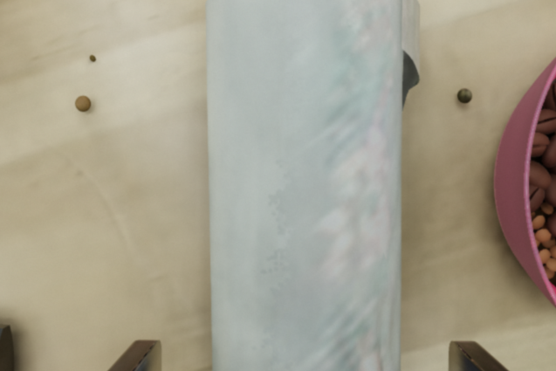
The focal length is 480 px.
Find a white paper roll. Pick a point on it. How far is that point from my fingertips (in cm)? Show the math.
Where the fingertips would meet: at (302, 360), depth ≈ 13.5 cm
White paper roll: at (326, 340), depth ≈ 11.4 cm
Forward = object depth - fingertip depth = 11.4 - 13.5 = -2.1 cm
Right of the fingertips ≈ 0.5 cm
Down from the fingertips ≈ -1.2 cm
Straight-line distance = √(forward² + right² + down²) = √((-2.1)² + 0.5² + (-1.2)²) = 2.5 cm
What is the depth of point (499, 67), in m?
0.165
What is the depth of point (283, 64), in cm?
11.3
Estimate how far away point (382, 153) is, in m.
0.117
